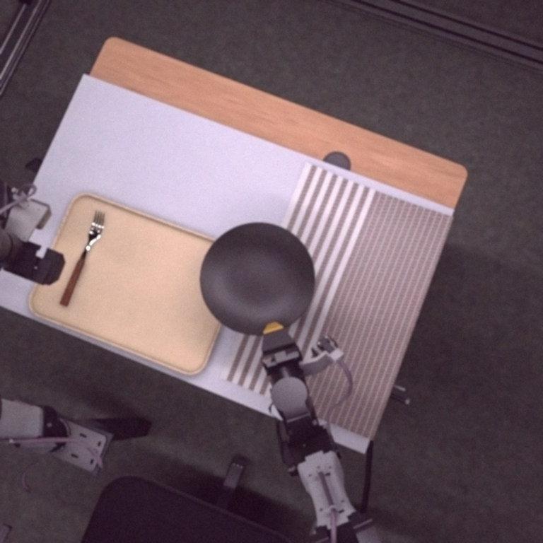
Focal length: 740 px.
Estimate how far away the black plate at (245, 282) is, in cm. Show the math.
Real size: about 20.9 cm
Opposite edges: (199, 278), (315, 278)
Apparent size = 315 - 199 = 116 px
Distance from the camera = focal length * real size / apparent size = 740 * 20.9 / 116 = 133.3 cm
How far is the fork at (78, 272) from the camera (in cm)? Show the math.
Real size: about 19.5 cm
Opposite edges: (65, 306), (101, 214)
Apparent size = sqrt((101 - 65)^2 + (306 - 214)^2) = 99 px
Distance from the camera = focal length * real size / apparent size = 740 * 19.5 / 99 = 145.8 cm
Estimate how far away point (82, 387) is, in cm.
214.6
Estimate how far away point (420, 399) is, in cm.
207.6
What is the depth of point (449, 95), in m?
2.233
